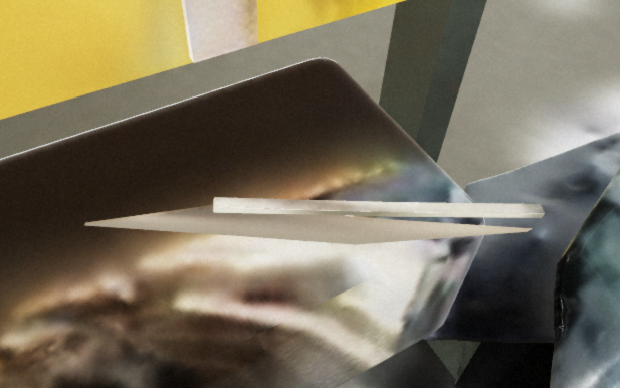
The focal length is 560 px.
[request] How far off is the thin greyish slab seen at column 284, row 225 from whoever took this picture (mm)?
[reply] around 245 mm
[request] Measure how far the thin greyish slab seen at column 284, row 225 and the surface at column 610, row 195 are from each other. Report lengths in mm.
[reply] around 304 mm
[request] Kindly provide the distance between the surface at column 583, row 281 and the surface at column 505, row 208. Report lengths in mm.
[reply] around 246 mm
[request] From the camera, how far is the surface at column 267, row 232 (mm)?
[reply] around 280 mm
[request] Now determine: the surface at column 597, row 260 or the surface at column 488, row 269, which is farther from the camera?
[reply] the surface at column 488, row 269
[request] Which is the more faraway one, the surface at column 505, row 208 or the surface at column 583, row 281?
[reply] the surface at column 583, row 281
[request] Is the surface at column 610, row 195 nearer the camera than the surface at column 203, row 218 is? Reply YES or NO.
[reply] NO
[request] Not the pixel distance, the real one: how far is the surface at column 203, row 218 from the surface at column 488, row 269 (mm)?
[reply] around 434 mm
